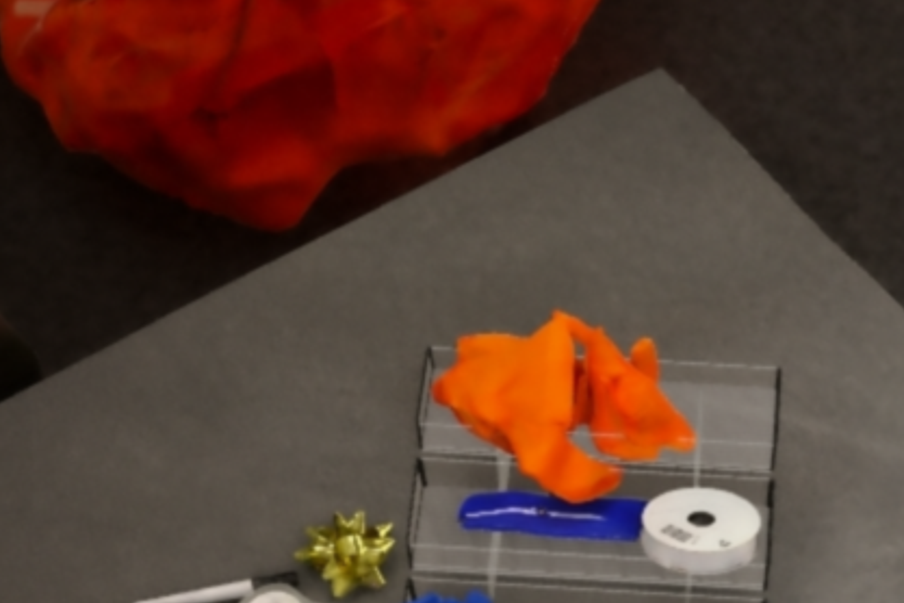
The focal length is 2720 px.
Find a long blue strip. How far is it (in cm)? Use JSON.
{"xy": [499, 517], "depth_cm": 192.0}
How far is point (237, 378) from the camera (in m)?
2.053
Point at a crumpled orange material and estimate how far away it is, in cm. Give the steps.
Pixel: (504, 369)
Edge pixels: (486, 437), (656, 358)
Span in pixels = sqrt((656 - 486)**2 + (437 - 358)**2) = 187 px
True span ~ 13.4 cm
Depth = focal length * true span / span in pixels = 2720 * 13.4 / 187 = 194.9 cm
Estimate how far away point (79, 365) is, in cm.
205.7
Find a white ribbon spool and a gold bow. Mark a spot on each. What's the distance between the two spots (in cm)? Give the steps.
White ribbon spool: at (675, 536), depth ~ 187.6 cm
Gold bow: at (337, 547), depth ~ 195.1 cm
Gap across the image ~ 24.3 cm
Depth gap = 195.1 - 187.6 = 7.5 cm
Total distance = sqrt(gap across the image**2 + depth gap**2) = sqrt(24.3**2 + 7.5**2) = 25.4 cm
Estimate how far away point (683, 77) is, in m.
3.230
